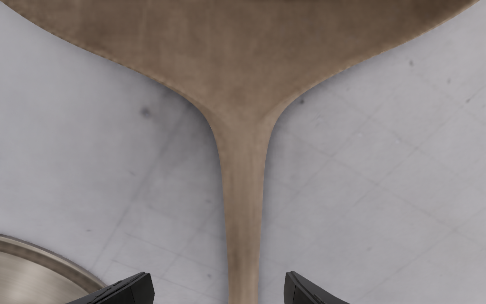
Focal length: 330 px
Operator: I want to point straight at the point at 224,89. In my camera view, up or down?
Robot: Up
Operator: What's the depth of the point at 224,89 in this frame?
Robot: 10.0cm
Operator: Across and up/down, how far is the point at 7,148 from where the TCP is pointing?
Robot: 7.6cm left, 2.7cm up
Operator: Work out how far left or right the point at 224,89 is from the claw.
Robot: 0.3cm right
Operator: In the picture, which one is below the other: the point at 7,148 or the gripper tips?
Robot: The gripper tips
